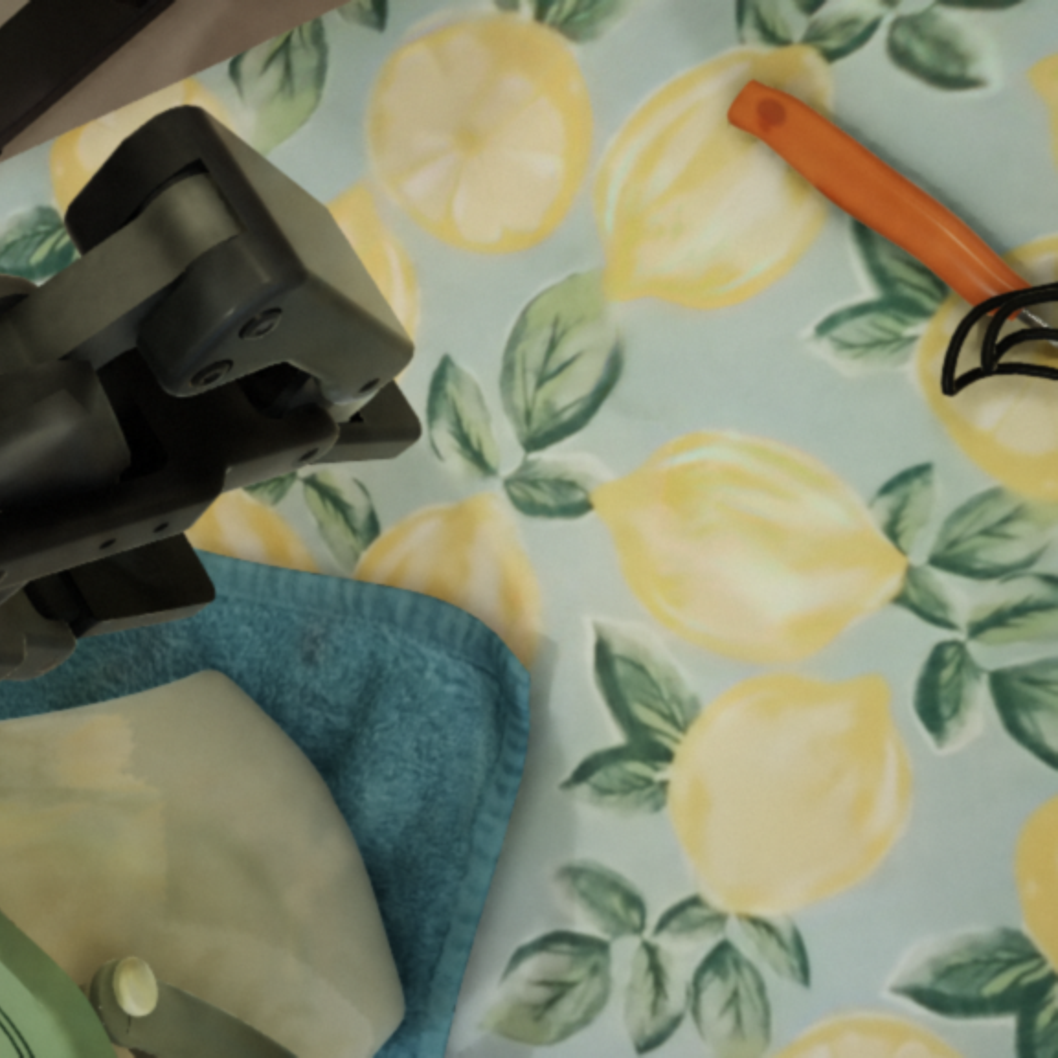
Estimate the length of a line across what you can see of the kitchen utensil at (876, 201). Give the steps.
Actual size ≈ 1.7 cm
Edges: (861, 222), (898, 172)
Size in pixels = √((898 - 861)² + (222 - 172)²) = 62 px
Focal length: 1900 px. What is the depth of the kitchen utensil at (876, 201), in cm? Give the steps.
Depth = focal length · actual size / size in pixels = 1900 · 1.7 / 62 = 52.1 cm
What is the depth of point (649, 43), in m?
0.587
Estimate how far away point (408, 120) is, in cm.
62.2
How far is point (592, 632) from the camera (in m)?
0.612
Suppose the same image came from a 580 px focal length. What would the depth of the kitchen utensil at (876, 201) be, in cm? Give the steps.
Depth = focal length · actual size / size in pixels = 580 · 1.7 / 62 = 15.9 cm
